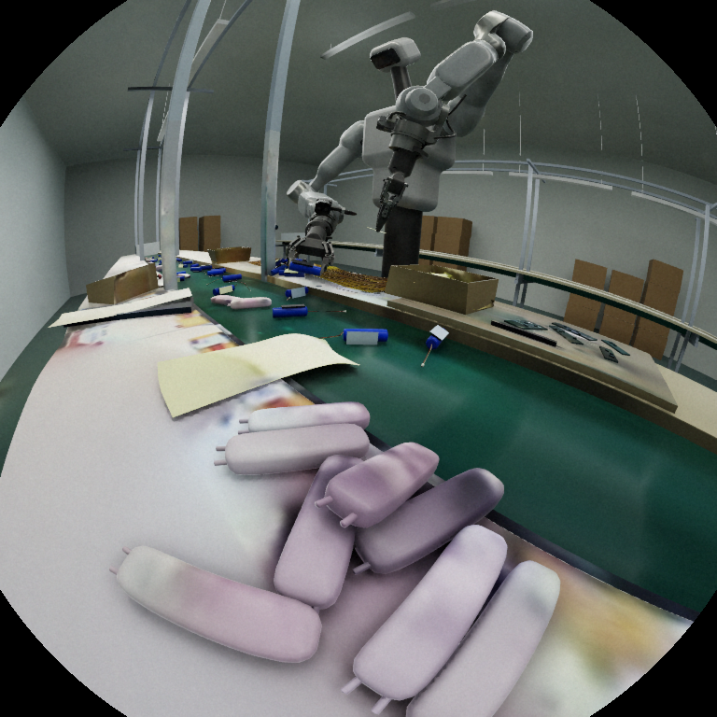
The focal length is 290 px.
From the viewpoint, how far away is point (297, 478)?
16.8 cm

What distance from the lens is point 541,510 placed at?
0.538ft

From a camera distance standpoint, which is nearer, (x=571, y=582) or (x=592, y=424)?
(x=571, y=582)

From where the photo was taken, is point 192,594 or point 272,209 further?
point 272,209

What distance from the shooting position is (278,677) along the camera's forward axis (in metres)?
0.061

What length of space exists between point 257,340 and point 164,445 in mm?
273

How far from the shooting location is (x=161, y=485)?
143 millimetres

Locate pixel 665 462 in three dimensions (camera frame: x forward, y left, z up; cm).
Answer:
(18.2, -33.9, -11.5)

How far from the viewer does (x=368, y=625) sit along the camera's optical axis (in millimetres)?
87

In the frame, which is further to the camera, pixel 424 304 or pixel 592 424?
pixel 424 304

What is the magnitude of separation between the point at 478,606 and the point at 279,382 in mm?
244

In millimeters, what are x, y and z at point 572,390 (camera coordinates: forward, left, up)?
(334, -300, -45)

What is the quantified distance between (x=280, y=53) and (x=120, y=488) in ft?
3.946

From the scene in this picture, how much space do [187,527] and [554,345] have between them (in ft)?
1.628

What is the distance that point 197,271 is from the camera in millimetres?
1180

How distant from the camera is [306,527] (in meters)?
0.117

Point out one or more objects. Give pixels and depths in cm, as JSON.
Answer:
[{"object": "pale purple pouch", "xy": [440, 610], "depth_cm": 8.1}, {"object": "flat brown board", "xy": [638, 368], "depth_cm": 33.8}, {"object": "pale yellow sheet", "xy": [205, 371], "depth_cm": 27.7}, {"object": "grey metal post", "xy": [269, 153], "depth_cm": 74.8}]

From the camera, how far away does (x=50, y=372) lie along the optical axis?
237 mm
